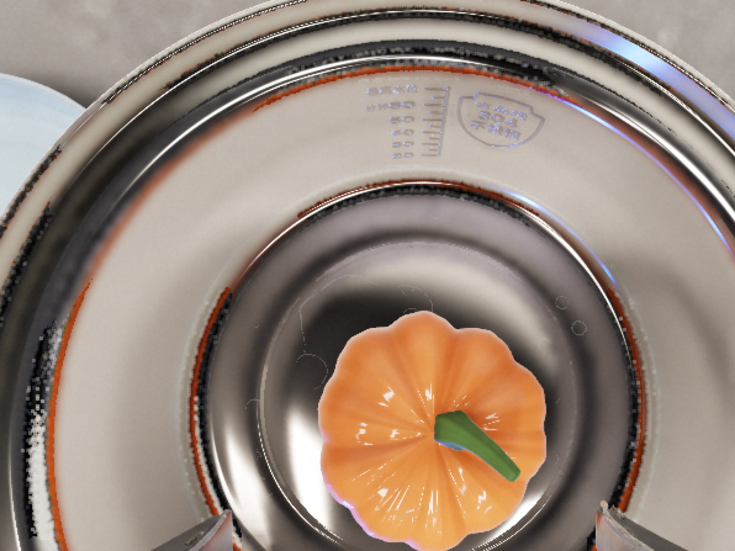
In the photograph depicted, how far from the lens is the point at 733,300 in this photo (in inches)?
5.51

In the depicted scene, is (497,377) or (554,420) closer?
(497,377)

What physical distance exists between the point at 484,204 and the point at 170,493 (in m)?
0.170

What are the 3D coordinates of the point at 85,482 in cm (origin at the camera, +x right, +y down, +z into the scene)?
(-7.9, 5.9, 14.9)

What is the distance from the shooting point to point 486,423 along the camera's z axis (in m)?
0.146

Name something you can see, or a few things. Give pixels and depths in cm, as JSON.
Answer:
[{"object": "orange pumpkin", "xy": [419, 466], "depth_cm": 14.7}]

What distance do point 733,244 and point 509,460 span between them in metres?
0.089

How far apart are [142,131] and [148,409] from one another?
0.316 ft

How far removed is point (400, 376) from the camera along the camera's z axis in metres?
0.152

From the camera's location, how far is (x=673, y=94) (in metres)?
0.138

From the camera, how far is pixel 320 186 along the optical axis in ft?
0.709

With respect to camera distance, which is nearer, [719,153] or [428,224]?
[719,153]

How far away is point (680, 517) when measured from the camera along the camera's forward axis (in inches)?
6.13

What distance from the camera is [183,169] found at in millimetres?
157

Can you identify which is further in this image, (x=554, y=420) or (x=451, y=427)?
(x=554, y=420)

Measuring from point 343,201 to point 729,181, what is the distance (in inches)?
5.76

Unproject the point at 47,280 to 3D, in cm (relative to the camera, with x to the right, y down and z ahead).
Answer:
(-8.3, 0.2, 14.3)

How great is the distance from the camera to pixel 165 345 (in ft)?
0.641
